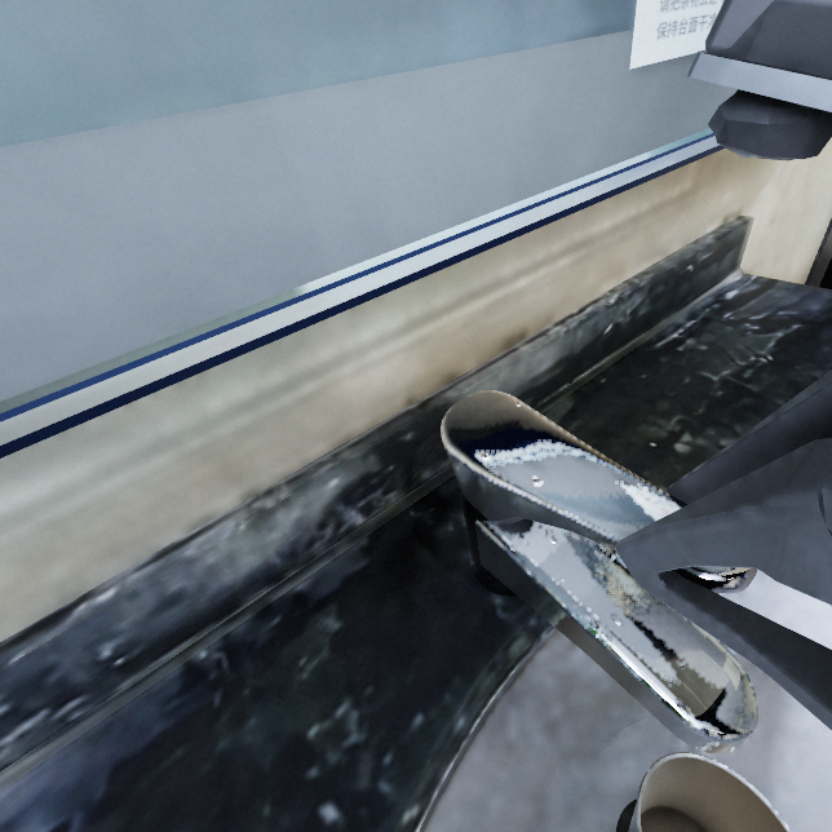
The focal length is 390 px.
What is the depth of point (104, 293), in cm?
11.2
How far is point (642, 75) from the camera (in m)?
0.198
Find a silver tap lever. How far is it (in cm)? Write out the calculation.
Position in the image: (561, 470)
Edge pixels: (528, 519), (578, 439)
Apparent size = √((578 - 528)² + (519 - 439)²) = 94 px
Physical size ≈ 4.0 cm
Depth = focal length × physical size / apparent size = 390 × 4.0 / 94 = 16.6 cm
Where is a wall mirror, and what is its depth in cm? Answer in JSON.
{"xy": [200, 231], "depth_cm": 11.9}
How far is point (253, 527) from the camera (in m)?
0.231
